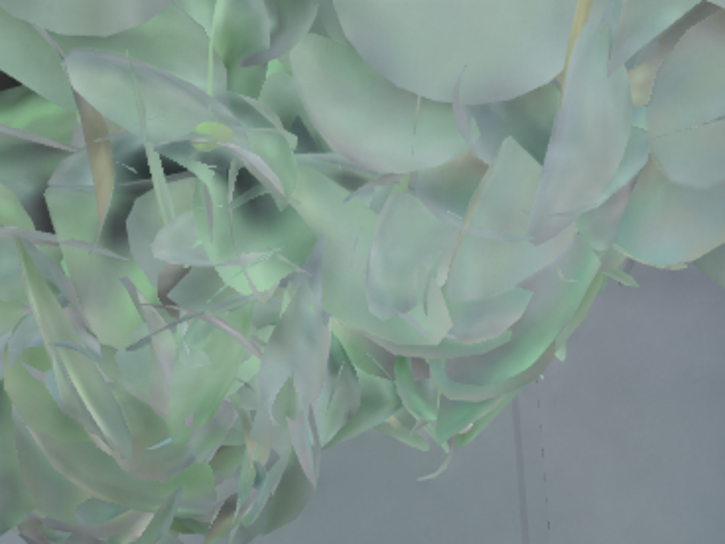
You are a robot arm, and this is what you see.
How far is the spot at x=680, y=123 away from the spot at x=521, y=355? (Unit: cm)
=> 2.9 cm
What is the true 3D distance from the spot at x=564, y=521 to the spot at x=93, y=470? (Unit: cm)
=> 25.5 cm
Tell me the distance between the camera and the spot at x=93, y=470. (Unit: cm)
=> 11.0 cm
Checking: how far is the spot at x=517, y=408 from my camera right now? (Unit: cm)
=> 35.5 cm
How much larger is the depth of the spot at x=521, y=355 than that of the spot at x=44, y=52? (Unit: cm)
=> 2.4 cm
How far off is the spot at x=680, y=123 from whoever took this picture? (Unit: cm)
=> 11.8 cm
